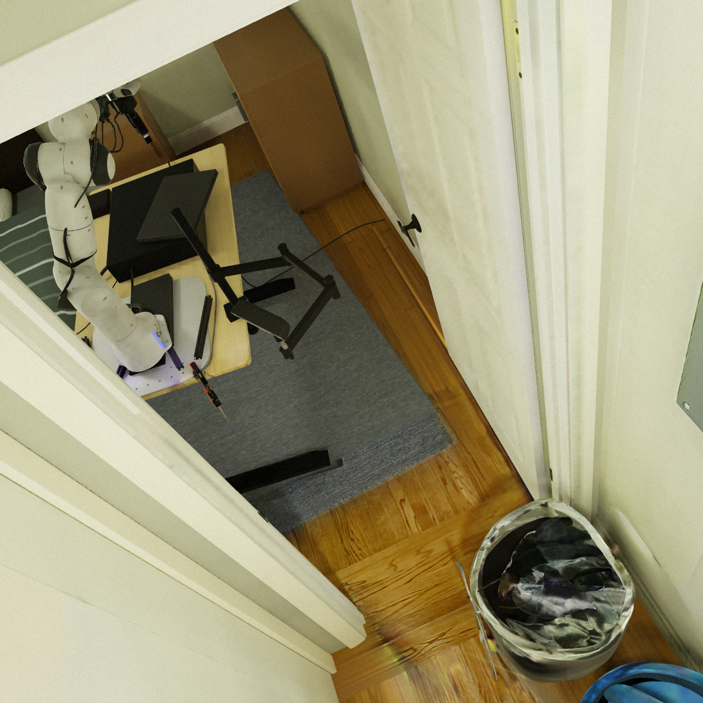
Operator: depth of pixel (586, 261)
Robot: 1.13 m
Operator: Pixel (179, 200) farther than pixel (501, 58) by?
Robot: 1.40 m
Operator: What's the depth of pixel (468, 380) in this frame?
Robot: 2.60 m
Operator: Relative to the camera, is the door seen at (483, 303) farther off than pixel (211, 524)? Write 1 for yes and 0 for no.
Robot: 1
